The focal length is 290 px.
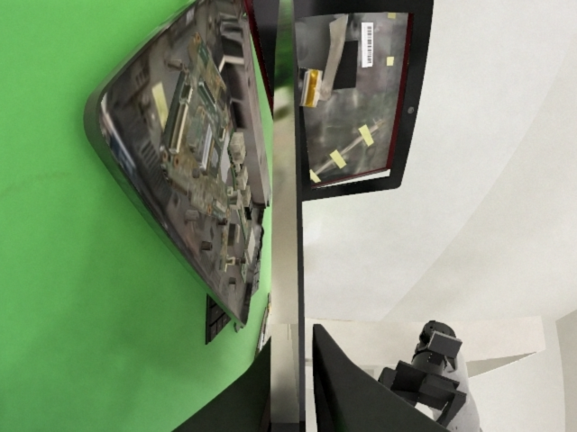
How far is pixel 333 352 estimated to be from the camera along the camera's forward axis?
7.6 cm

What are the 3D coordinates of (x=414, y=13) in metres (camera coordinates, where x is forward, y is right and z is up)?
(0.208, 0.115, 0.186)

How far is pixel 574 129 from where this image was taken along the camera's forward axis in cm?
38.6

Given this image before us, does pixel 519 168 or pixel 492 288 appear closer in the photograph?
pixel 519 168

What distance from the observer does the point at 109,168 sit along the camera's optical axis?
0.288 ft

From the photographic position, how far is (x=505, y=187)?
562 mm

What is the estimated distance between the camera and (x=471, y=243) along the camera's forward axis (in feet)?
2.514

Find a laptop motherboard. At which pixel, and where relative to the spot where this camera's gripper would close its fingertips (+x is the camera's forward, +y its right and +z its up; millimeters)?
(177, 154), offset (27, -57, 77)

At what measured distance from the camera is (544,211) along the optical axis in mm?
604

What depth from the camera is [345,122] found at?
1.034 ft

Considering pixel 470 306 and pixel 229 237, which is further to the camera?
pixel 470 306

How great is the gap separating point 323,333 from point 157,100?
12.0 cm

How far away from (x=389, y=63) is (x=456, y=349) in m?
0.360

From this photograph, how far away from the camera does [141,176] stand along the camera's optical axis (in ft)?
0.374

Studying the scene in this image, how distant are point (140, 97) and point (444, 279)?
1123 millimetres

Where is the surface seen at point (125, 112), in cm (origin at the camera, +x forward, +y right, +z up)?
(9.7, -6.3, 4.0)

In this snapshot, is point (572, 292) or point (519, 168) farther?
point (572, 292)

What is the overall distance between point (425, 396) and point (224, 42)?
1.675 feet
